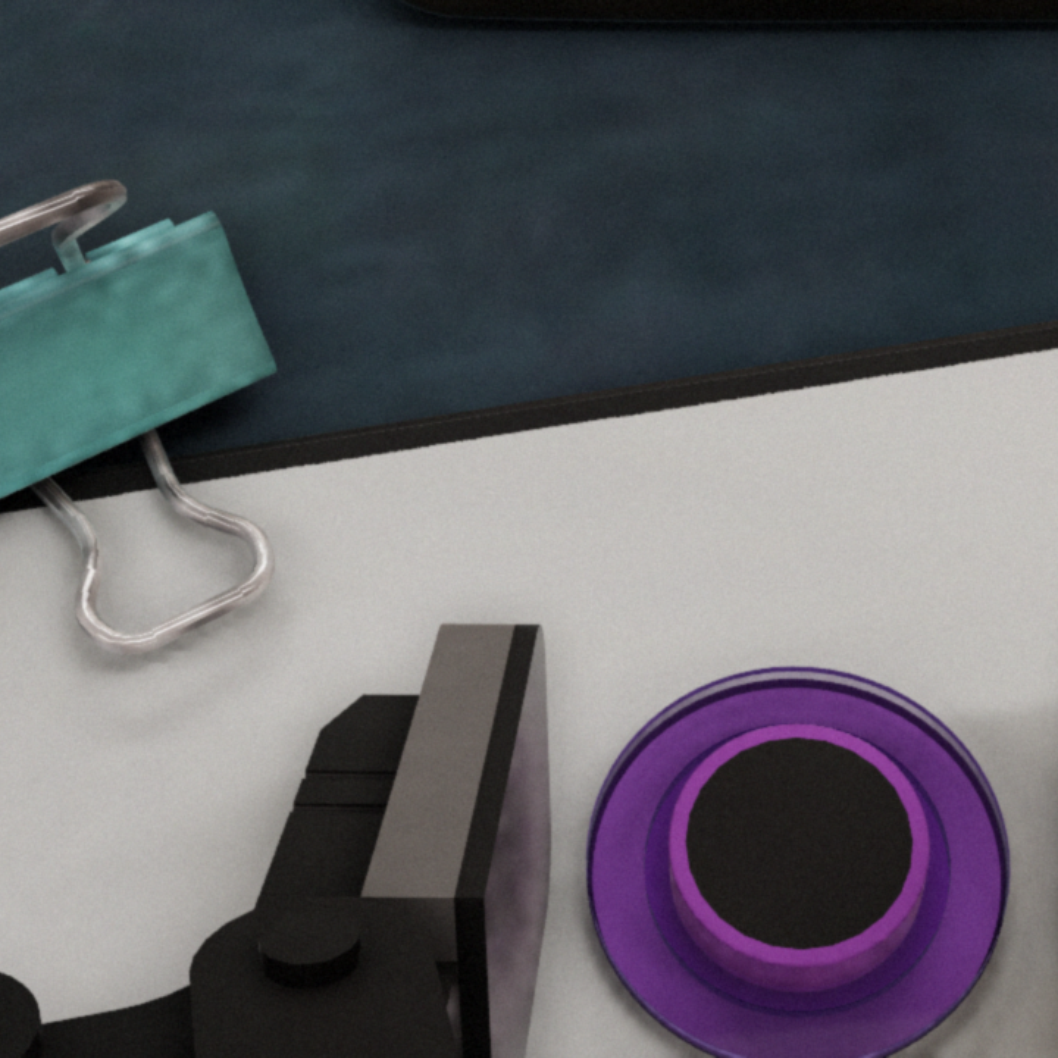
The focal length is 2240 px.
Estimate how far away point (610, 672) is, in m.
0.170
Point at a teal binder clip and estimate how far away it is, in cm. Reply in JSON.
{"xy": [193, 337], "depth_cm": 17.7}
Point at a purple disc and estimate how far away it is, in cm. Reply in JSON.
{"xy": [794, 880], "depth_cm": 15.5}
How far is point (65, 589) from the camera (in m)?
0.174
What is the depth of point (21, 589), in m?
0.174
